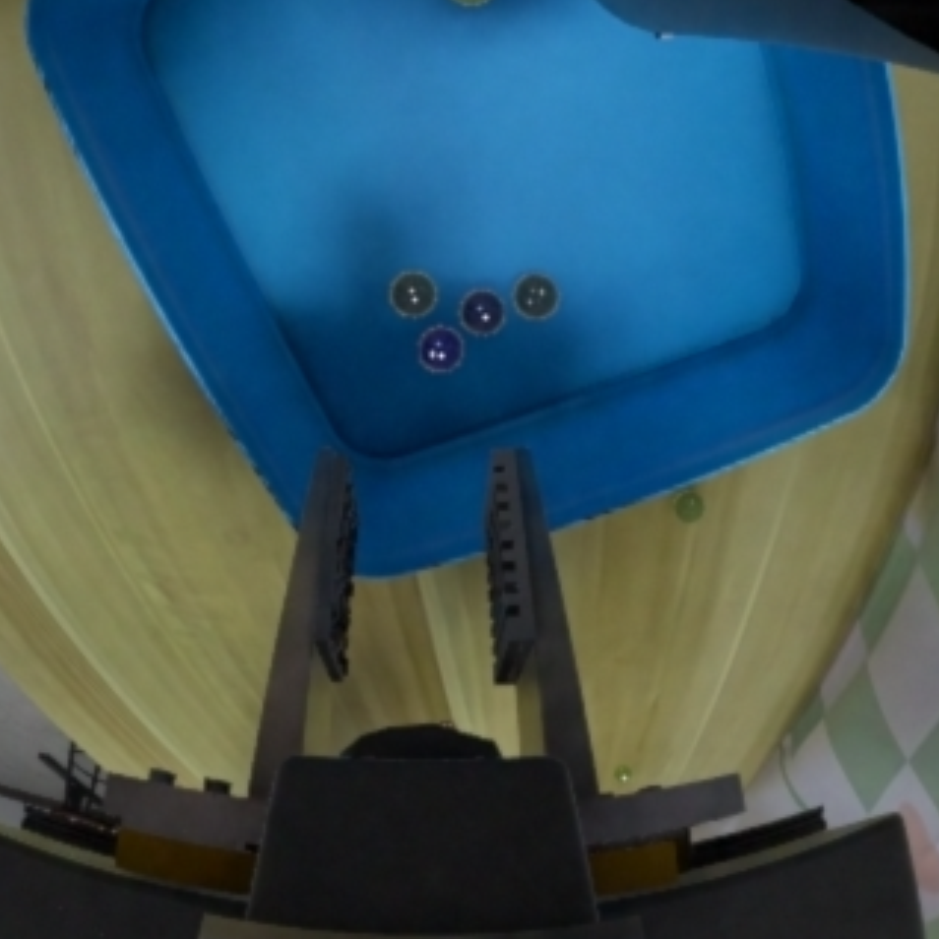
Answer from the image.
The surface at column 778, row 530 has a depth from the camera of 10 inches.
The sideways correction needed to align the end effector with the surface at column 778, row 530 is 7 inches right.
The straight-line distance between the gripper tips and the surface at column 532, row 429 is 4 inches.
